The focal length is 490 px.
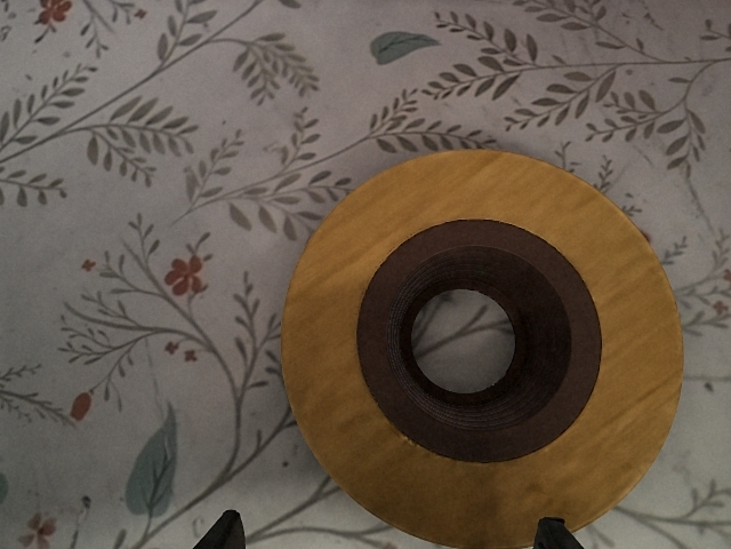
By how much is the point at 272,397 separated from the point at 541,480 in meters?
0.079

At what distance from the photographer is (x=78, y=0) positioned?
0.590 feet

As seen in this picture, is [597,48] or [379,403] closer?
[379,403]

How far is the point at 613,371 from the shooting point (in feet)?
0.393

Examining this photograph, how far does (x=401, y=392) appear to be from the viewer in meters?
0.122

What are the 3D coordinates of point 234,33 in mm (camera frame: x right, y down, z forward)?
(-46, -85, 174)

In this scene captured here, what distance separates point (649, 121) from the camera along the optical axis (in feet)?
0.522

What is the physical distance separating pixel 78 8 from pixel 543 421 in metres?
0.207

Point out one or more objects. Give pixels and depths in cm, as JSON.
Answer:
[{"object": "wooden ring", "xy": [446, 491], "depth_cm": 11.7}]

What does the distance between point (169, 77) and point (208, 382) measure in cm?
10.6

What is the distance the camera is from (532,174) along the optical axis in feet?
0.425

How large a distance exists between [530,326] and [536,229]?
0.032 metres

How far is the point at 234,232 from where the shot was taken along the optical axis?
0.161 meters

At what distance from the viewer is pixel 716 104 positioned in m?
0.159

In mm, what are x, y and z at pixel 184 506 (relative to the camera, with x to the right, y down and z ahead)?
(-54, 69, 147)

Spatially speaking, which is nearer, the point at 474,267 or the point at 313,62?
the point at 474,267

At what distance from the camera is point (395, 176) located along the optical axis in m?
0.132
